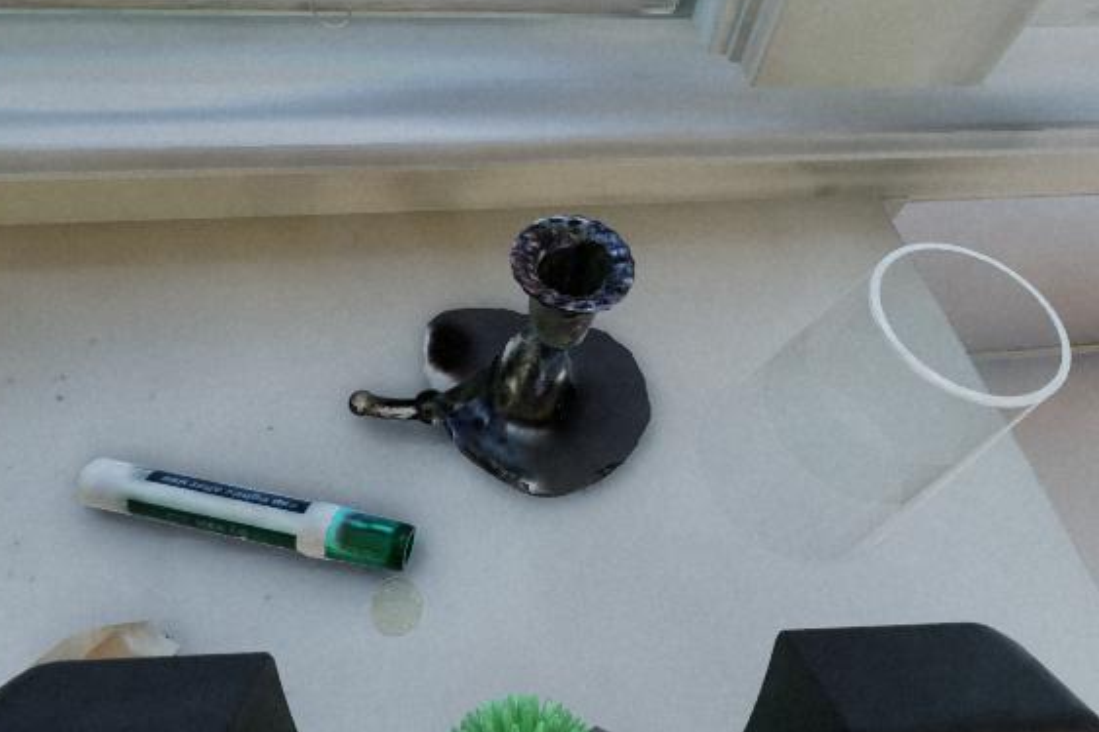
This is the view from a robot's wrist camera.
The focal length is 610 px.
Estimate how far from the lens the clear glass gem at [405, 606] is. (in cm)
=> about 21.0 centimeters
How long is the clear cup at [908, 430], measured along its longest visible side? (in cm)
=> about 12.7 centimeters
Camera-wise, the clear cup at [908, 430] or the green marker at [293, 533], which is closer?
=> the clear cup
